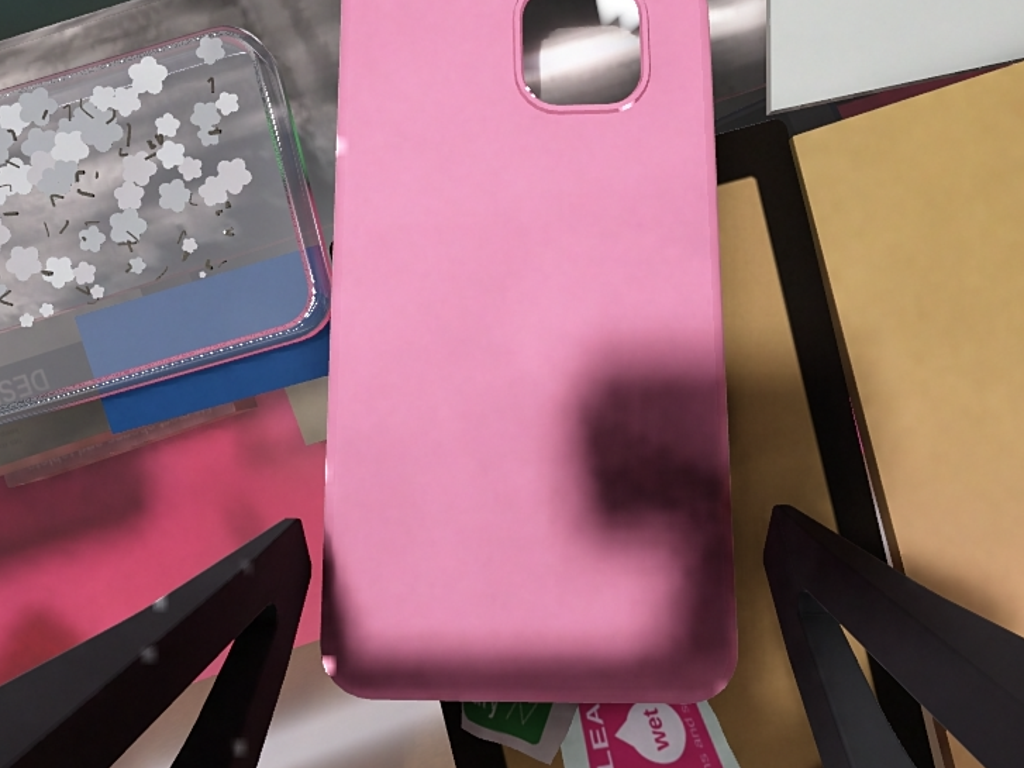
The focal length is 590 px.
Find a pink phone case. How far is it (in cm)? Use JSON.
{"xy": [586, 457], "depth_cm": 11.5}
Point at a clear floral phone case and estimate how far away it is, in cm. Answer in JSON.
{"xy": [142, 193], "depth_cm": 12.1}
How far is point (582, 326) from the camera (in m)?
0.117
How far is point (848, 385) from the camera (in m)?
0.130
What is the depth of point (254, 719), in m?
0.092
